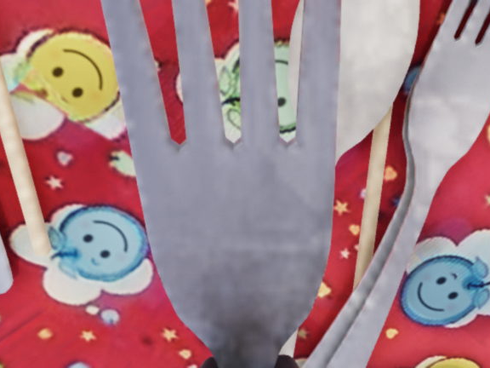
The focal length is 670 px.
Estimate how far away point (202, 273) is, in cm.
8.8
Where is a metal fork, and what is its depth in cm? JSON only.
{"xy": [225, 233], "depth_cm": 8.4}
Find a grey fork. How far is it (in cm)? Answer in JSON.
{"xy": [447, 135], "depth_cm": 18.5}
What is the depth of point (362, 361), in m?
0.220
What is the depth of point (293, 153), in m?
0.074
